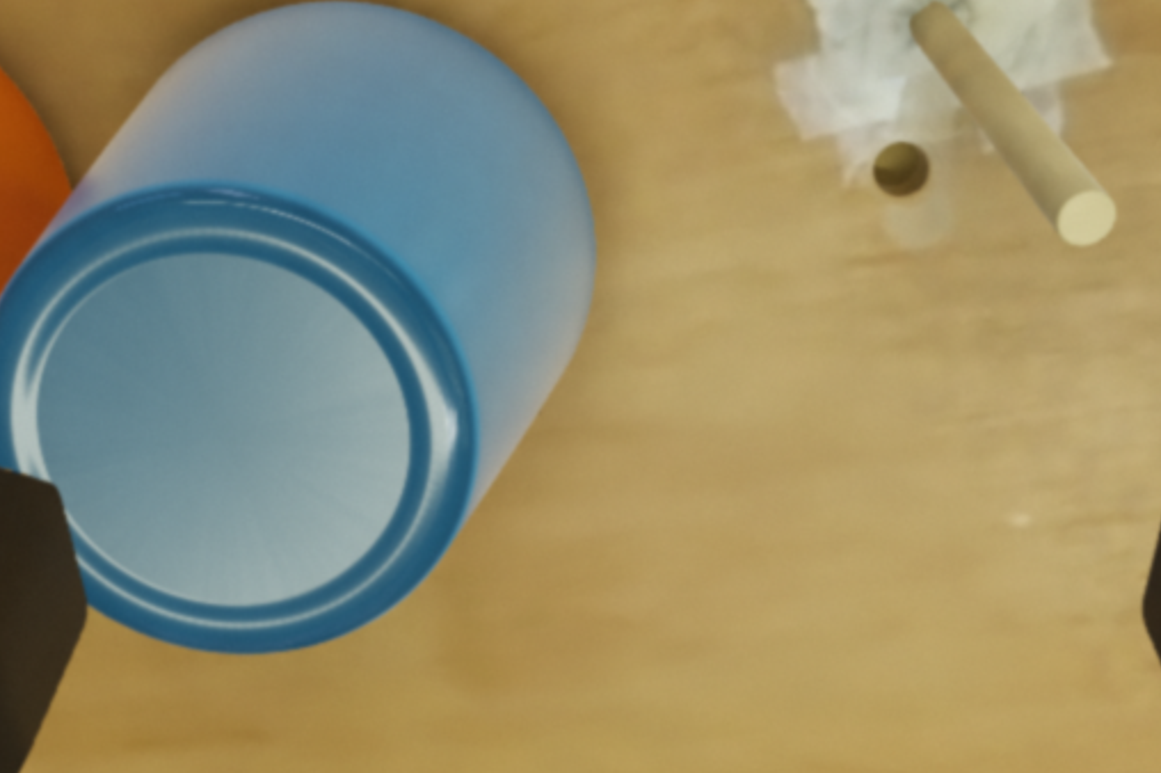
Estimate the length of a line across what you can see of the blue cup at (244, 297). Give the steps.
True span ≈ 5.5 cm
Edge pixels: (79, 183), (498, 473)
Span in pixels = √((498 − 79)² + (473 − 183)²) = 510 px
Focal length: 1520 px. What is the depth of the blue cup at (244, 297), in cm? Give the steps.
Depth = focal length × true span / span in pixels = 1520 × 5.5 / 510 = 16.4 cm
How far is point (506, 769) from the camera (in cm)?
27.3
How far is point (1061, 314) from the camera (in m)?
0.246
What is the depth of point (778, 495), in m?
0.256
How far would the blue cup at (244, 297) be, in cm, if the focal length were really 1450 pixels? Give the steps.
Depth = focal length × true span / span in pixels = 1450 × 5.5 / 510 = 15.6 cm
